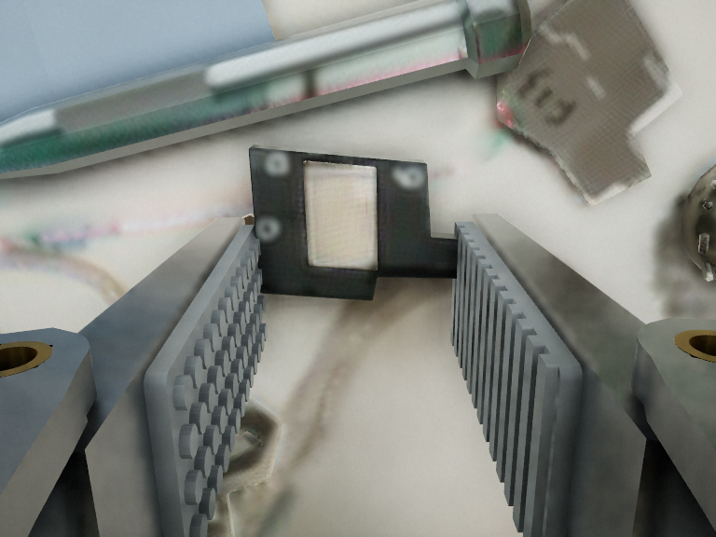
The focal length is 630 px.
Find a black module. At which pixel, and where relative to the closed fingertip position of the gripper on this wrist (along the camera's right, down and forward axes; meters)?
[321, 236], offset (-0.006, -0.008, -0.005)

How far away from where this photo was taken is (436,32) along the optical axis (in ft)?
0.319

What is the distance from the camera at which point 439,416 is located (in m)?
0.132

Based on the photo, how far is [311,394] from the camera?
0.130 metres

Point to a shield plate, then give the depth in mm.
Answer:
[564, 107], 110 mm

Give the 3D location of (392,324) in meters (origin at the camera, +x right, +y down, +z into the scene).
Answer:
(0.007, 0.011, 0.125)

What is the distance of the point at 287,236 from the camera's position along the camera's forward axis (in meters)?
0.103

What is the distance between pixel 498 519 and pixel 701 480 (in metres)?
0.114

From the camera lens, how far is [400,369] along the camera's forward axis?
0.128 metres

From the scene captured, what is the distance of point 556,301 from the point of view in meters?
0.067

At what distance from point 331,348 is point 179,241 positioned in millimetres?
36

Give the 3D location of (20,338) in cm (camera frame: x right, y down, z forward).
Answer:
(-2.6, 0.5, 4.9)

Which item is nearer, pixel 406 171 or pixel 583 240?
pixel 406 171

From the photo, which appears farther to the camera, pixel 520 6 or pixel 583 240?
pixel 583 240

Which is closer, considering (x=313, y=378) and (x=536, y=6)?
(x=536, y=6)

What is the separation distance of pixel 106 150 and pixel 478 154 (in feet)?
0.211

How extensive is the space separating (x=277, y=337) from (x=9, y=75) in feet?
0.217

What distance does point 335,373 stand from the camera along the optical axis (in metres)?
0.128

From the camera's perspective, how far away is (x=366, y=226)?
0.333 ft
